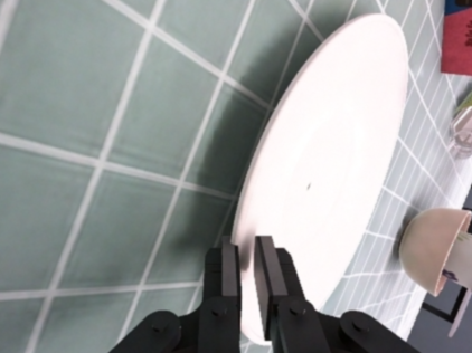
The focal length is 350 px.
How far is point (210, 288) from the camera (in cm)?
12.7
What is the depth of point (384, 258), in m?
0.428
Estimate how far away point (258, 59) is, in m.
0.154
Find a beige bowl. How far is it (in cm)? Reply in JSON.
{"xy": [443, 225], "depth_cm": 41.3}
